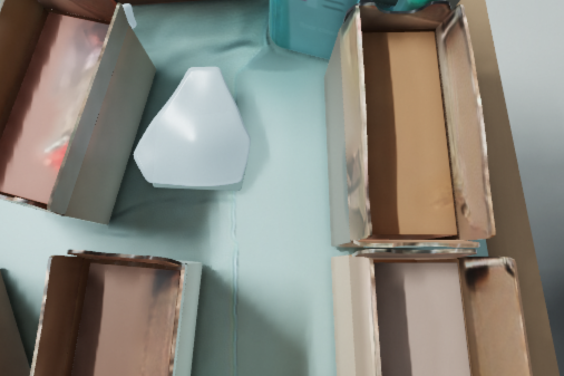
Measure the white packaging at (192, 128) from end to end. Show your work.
Actual span: about 14.6 cm
Opposite edges: (190, 188), (195, 67)
Apparent span = sqrt((195 - 190)^2 + (188 - 67)^2) = 121 px
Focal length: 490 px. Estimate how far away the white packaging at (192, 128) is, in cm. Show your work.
Distance from the camera = focal length * actual span / apparent span = 490 * 14.6 / 121 = 59.1 cm
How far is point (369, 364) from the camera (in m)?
0.39
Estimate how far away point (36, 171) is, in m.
0.48
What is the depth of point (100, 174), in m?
0.54
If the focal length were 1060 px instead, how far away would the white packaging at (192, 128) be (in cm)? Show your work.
Distance from the camera = focal length * actual span / apparent span = 1060 * 14.6 / 121 = 127.9 cm
